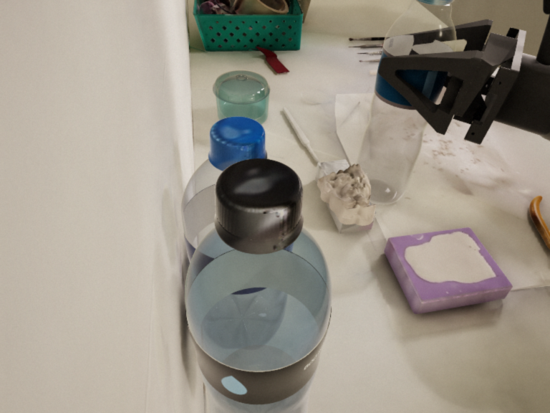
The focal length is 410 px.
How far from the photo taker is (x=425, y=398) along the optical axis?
1.009 ft

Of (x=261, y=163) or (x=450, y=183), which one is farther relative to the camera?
(x=450, y=183)

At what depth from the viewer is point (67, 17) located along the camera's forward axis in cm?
6.1

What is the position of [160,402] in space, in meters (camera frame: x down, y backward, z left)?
(0.055, -0.113, 0.032)

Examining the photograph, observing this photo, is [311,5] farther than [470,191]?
Yes

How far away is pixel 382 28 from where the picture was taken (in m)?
0.85

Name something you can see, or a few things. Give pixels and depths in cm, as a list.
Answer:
- clear domed lid (258, 86): 53.5 cm
- white plaster cast (440, 257): 38.0 cm
- purple mold (450, 292): 35.2 cm
- lumpy chunk (340, 188): 41.6 cm
- teal plastic basket (204, 21): 69.3 cm

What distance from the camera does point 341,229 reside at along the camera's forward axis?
1.377 ft

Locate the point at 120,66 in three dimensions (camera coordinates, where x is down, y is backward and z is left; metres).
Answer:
(-0.034, -0.098, 0.037)

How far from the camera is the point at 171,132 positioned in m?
0.22

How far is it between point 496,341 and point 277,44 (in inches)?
23.41

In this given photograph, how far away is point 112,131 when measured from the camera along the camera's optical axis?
0.08 metres

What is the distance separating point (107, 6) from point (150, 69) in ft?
0.22

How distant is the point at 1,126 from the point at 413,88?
357 mm

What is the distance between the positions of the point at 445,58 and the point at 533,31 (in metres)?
1.09

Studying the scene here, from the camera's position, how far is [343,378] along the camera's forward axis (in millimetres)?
315

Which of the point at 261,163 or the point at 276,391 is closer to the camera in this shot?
the point at 261,163

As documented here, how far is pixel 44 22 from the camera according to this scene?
5.1 cm
